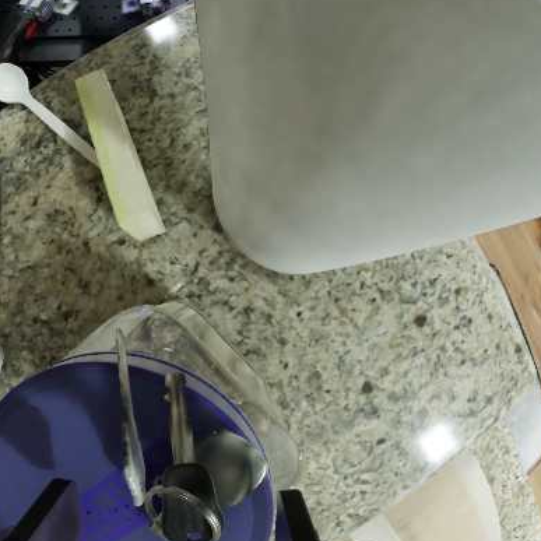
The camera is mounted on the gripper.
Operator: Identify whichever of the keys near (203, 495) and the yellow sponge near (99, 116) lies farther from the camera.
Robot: It would be the yellow sponge.
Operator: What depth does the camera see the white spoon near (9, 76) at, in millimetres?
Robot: 280 millimetres or so.
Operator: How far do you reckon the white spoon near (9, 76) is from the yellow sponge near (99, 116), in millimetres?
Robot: Best guess: 168 millimetres.
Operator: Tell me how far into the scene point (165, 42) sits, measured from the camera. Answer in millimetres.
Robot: 300 millimetres or so.
